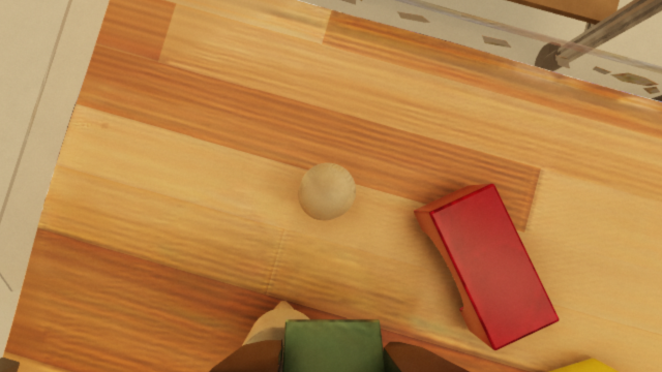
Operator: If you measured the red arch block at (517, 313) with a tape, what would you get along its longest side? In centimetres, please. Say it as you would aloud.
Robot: six centimetres
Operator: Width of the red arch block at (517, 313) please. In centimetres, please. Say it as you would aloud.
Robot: three centimetres
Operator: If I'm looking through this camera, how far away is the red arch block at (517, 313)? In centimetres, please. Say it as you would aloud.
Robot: seventeen centimetres
